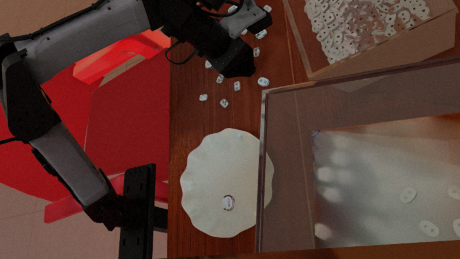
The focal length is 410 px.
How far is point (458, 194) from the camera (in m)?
0.51
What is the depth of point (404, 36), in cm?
51.6
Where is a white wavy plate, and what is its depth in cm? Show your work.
Pixel: (202, 188)
Opposite edges: (216, 237), (221, 131)
Size in pixels = √((221 - 216)² + (237 - 131)²) = 106 px
Actual size ≈ 18.7 cm
Depth = focal length · actual size / size in pixels = 410 · 18.7 / 106 = 72.3 cm
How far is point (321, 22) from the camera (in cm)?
66.2
